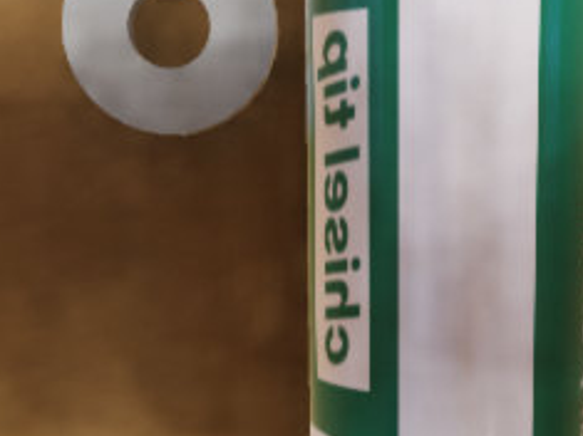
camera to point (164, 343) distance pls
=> 4.0 in.
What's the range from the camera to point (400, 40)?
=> 2.5 in.
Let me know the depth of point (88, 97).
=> 4.0 in.
